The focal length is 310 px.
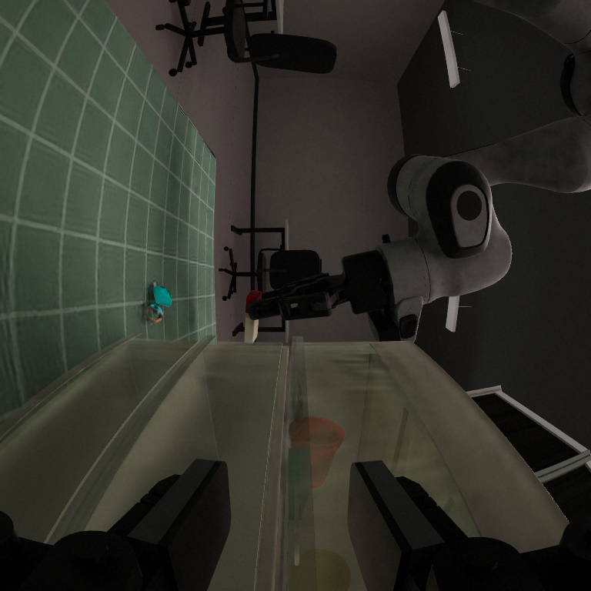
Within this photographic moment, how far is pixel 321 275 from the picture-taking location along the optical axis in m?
0.390

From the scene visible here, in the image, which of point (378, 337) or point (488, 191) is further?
point (378, 337)

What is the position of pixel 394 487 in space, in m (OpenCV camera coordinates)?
(0.019, 0.037, 0.048)

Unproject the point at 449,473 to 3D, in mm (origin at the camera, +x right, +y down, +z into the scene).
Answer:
(53, 61, 83)

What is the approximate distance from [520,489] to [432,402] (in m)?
0.062

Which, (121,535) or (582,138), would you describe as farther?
(582,138)

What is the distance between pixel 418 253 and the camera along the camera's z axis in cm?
33.2

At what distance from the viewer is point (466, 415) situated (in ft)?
0.369

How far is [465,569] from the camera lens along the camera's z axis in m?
0.021

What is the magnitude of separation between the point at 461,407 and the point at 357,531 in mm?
91

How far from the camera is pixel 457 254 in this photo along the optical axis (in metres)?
0.308

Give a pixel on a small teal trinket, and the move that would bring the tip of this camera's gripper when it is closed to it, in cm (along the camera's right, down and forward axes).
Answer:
(159, 293), offset (-12.4, -5.1, 20.5)

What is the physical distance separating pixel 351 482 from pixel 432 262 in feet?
1.025

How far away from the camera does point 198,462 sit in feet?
0.197

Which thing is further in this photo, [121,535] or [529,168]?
[529,168]

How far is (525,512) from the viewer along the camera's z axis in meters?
0.058

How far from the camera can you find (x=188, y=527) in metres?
0.038

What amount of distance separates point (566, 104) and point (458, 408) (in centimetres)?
58.1
